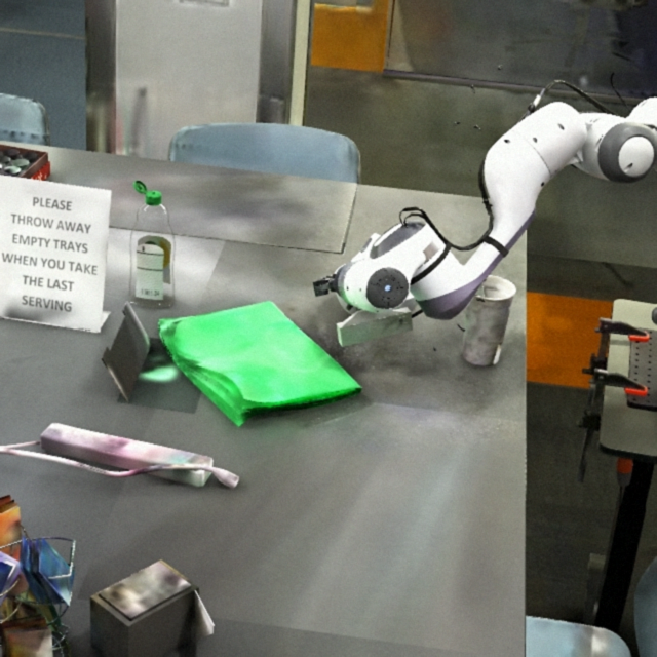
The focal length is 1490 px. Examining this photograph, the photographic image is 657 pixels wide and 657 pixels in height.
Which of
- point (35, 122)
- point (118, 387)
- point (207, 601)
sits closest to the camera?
point (207, 601)

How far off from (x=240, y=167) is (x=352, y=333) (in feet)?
4.161

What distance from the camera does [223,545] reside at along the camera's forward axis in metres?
2.186

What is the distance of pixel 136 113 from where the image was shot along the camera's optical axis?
4475 millimetres

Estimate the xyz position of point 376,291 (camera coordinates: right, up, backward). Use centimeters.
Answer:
(7.8, 6.1, -244.2)

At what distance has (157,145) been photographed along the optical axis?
4.517 meters

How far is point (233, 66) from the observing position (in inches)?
171.91

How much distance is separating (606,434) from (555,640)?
0.396 meters

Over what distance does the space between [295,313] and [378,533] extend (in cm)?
67.7

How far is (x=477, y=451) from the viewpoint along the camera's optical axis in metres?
2.449

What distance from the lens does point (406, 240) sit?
247.9 centimetres

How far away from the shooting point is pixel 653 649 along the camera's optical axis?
2531 millimetres

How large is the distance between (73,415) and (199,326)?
32.1cm

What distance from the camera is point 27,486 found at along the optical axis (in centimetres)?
227.8

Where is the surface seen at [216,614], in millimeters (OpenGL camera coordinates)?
(-155, -394, -2053)

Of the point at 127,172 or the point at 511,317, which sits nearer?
the point at 511,317

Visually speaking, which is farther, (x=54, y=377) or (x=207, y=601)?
(x=54, y=377)
